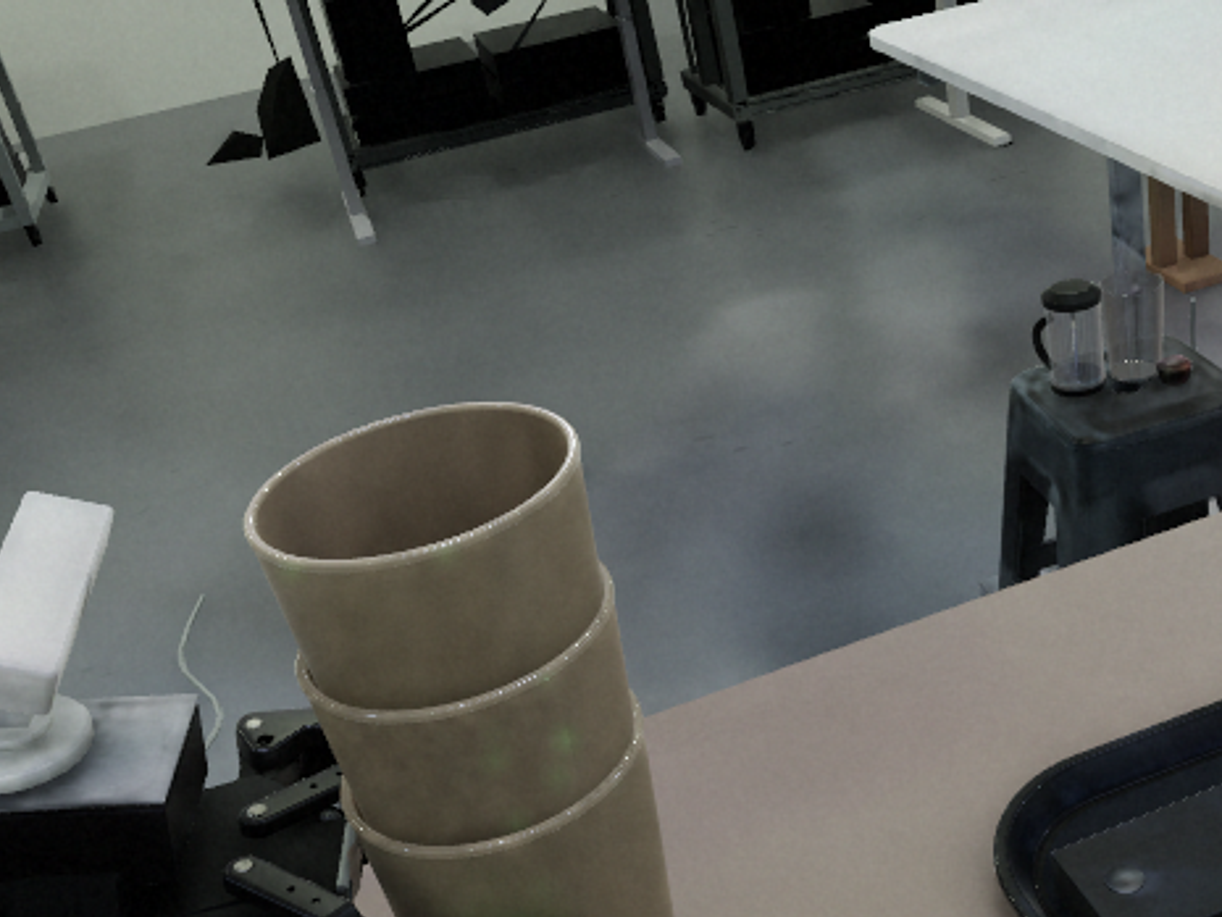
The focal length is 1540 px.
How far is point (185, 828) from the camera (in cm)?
43.4
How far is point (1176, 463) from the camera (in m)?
1.892
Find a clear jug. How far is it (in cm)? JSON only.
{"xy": [1139, 311], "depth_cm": 192.7}
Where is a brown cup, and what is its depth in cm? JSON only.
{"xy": [437, 574], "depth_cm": 37.5}
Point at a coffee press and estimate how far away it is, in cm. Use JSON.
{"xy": [1068, 300], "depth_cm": 191.1}
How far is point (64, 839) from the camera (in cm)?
41.0
